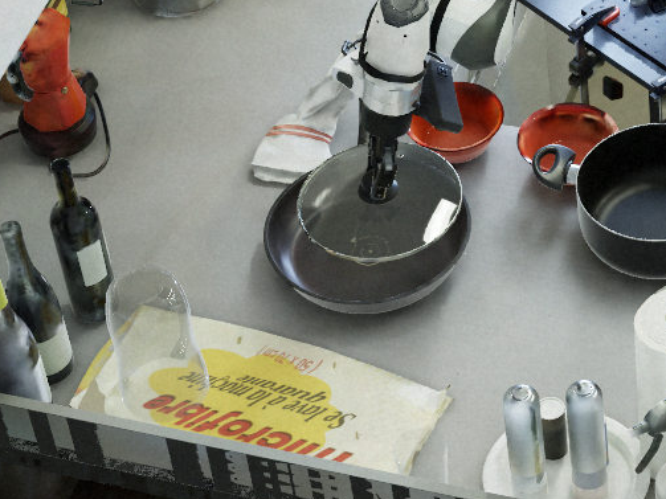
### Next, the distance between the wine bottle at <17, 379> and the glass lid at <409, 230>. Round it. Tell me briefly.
It's about 0.6 m.

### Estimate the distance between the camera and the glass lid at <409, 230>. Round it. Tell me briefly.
Roughly 4.2 m.

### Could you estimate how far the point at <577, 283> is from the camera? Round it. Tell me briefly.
Roughly 4.2 m from the viewpoint.

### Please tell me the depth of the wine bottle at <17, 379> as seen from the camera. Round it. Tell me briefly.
4.1 m from the camera.

